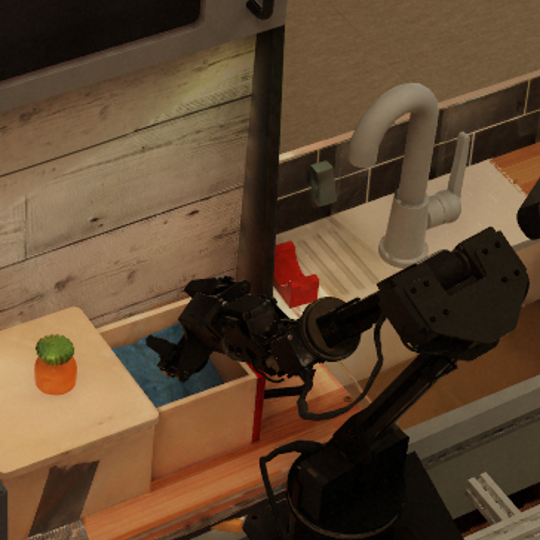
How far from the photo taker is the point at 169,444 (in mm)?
1992

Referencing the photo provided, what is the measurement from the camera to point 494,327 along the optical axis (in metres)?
1.570

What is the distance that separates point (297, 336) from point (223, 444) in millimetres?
315

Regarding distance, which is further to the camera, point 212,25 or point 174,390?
point 174,390

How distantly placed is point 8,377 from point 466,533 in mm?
577

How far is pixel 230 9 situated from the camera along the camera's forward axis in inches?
75.11

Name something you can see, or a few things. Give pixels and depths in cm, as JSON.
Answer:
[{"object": "orange toy", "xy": [54, 379], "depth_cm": 192.5}, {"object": "tap lever", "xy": [448, 198], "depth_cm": 223.8}, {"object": "tap spout", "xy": [423, 101], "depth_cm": 210.3}]

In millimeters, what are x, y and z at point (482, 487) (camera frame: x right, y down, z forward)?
(187, 191, 1999)

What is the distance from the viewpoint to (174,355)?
1897mm

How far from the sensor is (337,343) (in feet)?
5.656

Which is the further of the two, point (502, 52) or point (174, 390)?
point (502, 52)

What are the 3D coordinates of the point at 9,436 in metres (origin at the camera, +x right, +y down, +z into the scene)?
(-0.218, 0.140, 1.904)

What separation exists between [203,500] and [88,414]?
0.476 ft

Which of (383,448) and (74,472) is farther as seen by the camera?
(74,472)

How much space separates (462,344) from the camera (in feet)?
5.206

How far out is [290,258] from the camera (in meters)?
2.214

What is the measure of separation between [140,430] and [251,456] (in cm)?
14.4

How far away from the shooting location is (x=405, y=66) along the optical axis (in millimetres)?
3355
